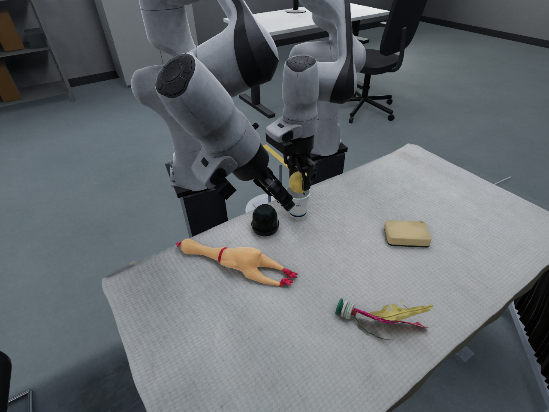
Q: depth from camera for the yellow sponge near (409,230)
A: 942 millimetres
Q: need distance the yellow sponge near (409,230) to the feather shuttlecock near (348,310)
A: 329 millimetres
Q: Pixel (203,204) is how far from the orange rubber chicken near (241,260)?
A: 396 millimetres
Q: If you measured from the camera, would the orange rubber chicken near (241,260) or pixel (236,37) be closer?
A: pixel (236,37)
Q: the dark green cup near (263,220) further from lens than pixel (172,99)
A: yes
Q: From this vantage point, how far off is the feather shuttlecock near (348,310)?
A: 749 millimetres
